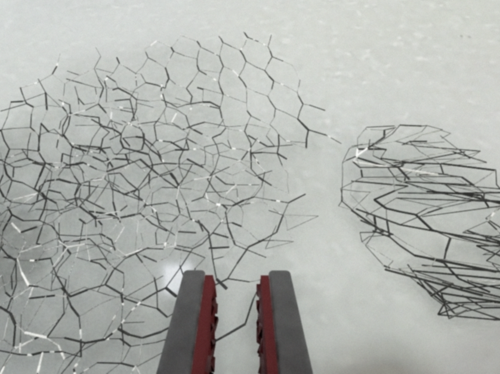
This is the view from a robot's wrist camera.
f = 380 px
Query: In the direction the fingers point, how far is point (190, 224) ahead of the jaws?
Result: about 5.9 cm
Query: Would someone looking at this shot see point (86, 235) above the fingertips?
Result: yes
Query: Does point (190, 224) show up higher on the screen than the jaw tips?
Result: yes
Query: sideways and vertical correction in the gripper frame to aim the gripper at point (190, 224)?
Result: left: 2.0 cm, down: 1.3 cm
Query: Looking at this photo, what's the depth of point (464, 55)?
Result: about 23.0 cm
